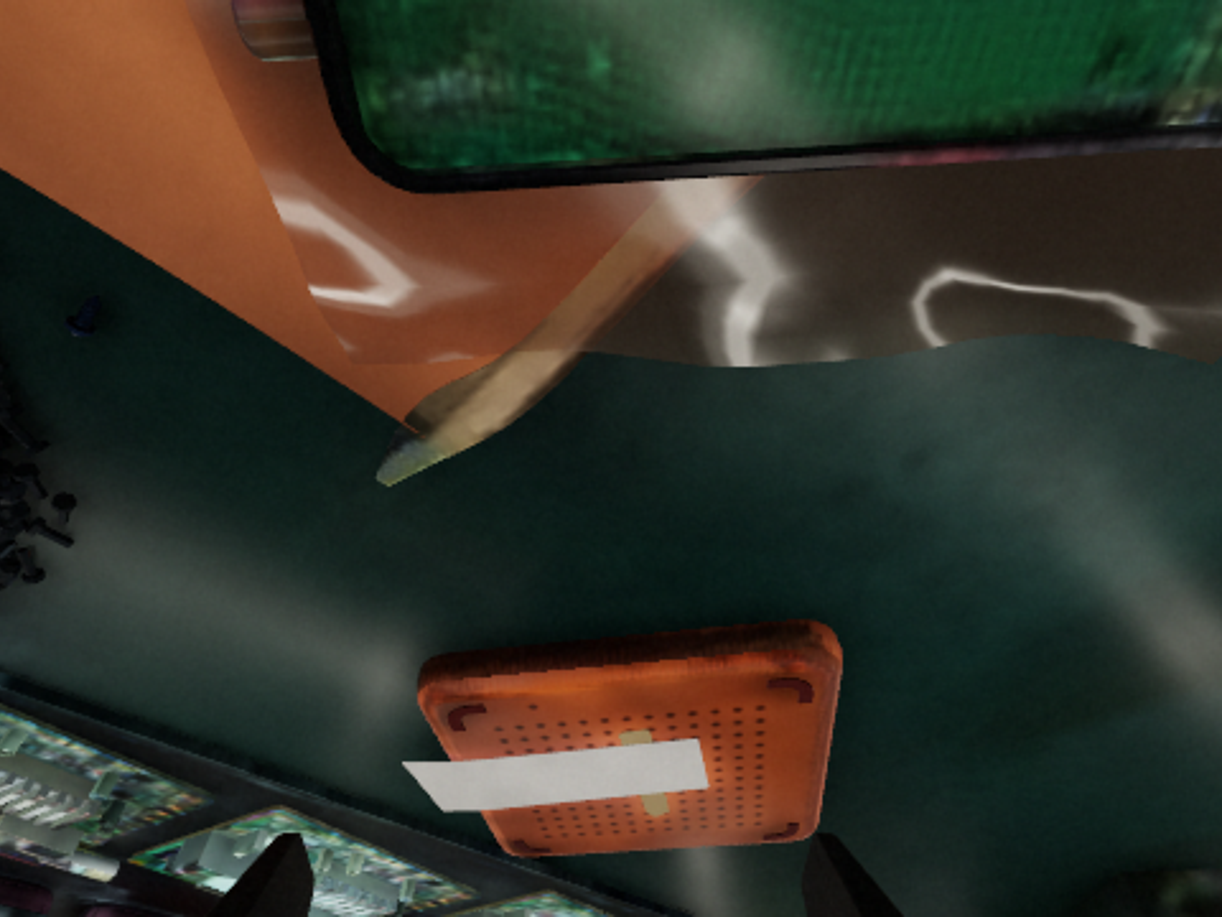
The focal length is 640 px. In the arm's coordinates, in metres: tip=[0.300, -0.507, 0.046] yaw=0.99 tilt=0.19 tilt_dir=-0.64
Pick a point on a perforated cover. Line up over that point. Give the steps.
Perforated cover: pixel (670, 696)
Where the gripper would land: (566, 526)
Offset right in the image ~ 0.030 m
Offset up in the image ~ -0.056 m
Image right, in the arm's axes = (cos(yaw), sin(yaw)) = (cos(0.99), sin(0.99)) = (0.549, 0.836)
Image up, in the arm's axes = (-sin(yaw), cos(yaw)) = (-0.836, 0.549)
Move = offset right * image right + offset up * image up = 0.030 * (0.549, 0.836) + (-0.056) * (-0.836, 0.549) = (0.063, -0.006) m
Goal = tip + move = (0.300, -0.507) + (0.063, -0.006) = (0.363, -0.513) m
Length of the move = sqrt(0.063**2 + (-0.006)**2) = 0.063 m
Lined up before the move (within 0.02 m)? 0.063 >= 0.02, so no
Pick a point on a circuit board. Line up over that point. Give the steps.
Circuit board: pixel (44, 773)
Where the gripper would land: (566, 526)
Offset right in the image ~ -0.188 m
Offset up in the image ~ -0.115 m
Image right, in the arm's axes = (cos(yaw), sin(yaw)) = (cos(0.99), sin(0.99)) = (0.549, 0.836)
Image up, in the arm's axes = (-sin(yaw), cos(yaw)) = (-0.836, 0.549)
Move = offset right * image right + offset up * image up = -0.188 * (0.549, 0.836) + (-0.115) * (-0.836, 0.549) = (-0.007, -0.220) m
Goal = tip + move = (0.300, -0.507) + (-0.007, -0.220) = (0.293, -0.727) m
Length of the move = sqrt((-0.007)**2 + (-0.220)**2) = 0.220 m
Lined up before the move (within 0.02 m)? 0.220 >= 0.02, so no
